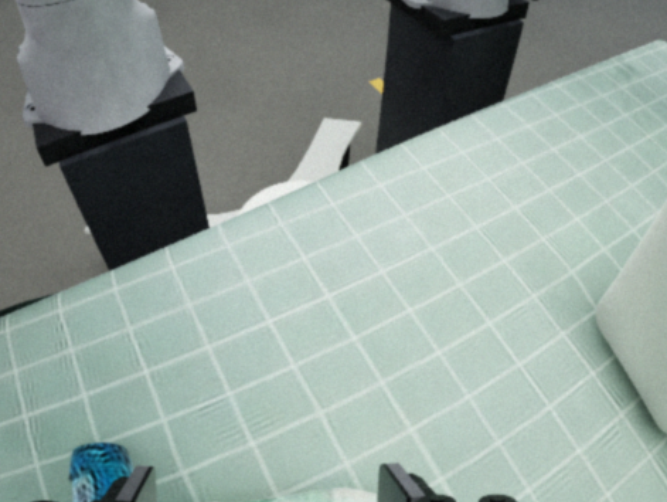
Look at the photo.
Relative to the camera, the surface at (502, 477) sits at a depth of 31.5 cm.
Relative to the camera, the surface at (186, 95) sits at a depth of 50.0 cm.
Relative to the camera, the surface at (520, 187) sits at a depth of 47.1 cm.
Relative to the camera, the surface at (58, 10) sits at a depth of 36.9 cm.
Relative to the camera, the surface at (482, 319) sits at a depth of 38.7 cm.
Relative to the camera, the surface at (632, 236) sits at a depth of 44.3 cm.
